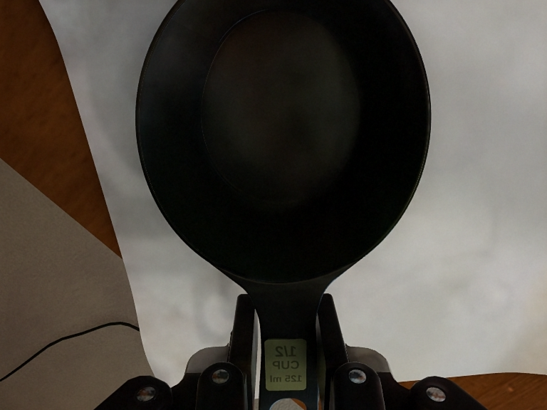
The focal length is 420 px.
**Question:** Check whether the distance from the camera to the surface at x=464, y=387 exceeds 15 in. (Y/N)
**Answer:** N

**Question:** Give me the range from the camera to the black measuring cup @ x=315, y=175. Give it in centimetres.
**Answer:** 15.7 cm from the camera.

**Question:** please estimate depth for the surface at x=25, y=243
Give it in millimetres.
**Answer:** I'd say 1092 mm.

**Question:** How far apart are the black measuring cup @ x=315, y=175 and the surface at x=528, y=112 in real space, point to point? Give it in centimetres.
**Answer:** About 9.8 cm.

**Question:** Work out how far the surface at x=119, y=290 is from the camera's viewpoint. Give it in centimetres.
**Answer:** Roughly 113.8 cm from the viewpoint.

